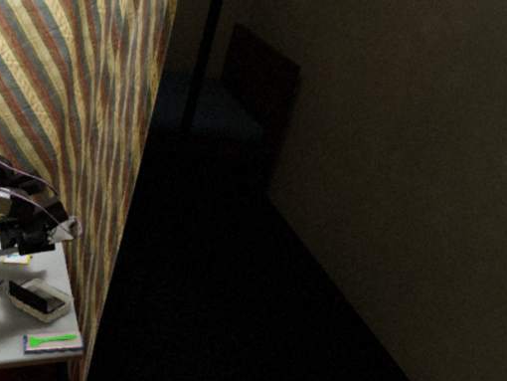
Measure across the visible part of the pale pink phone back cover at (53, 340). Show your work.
Real size: about 14.9 cm
Edges: (25, 343), (81, 339)
Size in the image = sqrt((81 - 25)^2 + (343 - 339)^2) = 56 px
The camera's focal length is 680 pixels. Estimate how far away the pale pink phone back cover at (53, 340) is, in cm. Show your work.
Distance from the camera = focal length * real size / size in the image = 680 * 14.9 / 56 = 180.9 cm
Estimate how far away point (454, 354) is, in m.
2.165
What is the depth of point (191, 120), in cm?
133.4
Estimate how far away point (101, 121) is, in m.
2.047
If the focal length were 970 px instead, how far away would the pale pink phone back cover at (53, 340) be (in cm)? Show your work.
Distance from the camera = focal length * real size / size in the image = 970 * 14.9 / 56 = 258.1 cm
